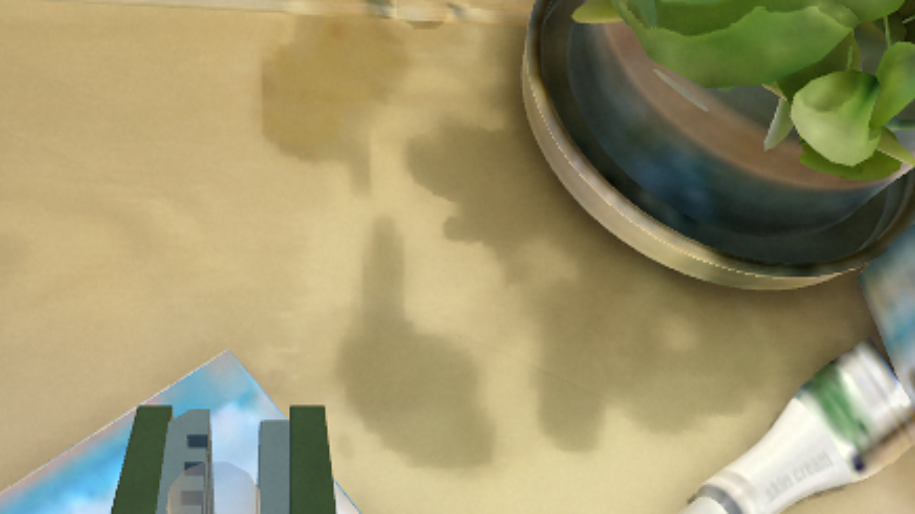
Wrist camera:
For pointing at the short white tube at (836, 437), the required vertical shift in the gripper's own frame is down.
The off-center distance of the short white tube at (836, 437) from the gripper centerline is 0.177 metres to the right.
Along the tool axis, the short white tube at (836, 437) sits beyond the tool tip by 0.212 metres.
